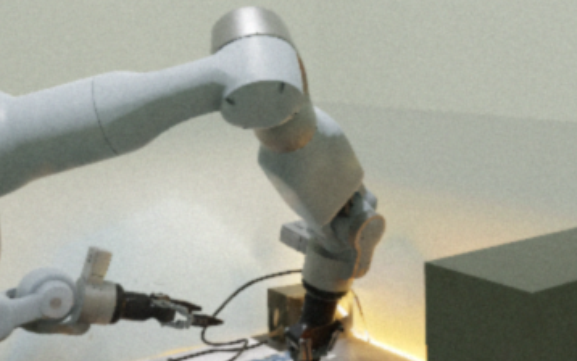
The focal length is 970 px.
depth of the spot at 37,95 (mm): 1023
depth of the spot at 560,295 (mm): 967
depth of the spot at 500,305 (mm): 985
